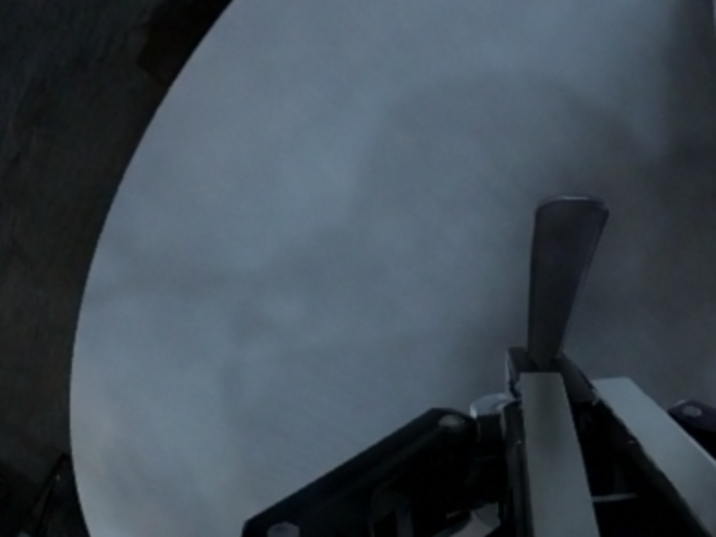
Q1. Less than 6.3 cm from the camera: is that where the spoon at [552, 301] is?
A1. no

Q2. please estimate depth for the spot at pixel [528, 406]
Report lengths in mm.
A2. about 103 mm

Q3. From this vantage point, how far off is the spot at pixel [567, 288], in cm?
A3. about 13.6 cm

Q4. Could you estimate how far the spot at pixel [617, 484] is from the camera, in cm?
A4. about 9.6 cm

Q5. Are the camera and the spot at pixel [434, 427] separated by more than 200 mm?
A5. no

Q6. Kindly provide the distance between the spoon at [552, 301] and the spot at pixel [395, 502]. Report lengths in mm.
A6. about 70 mm

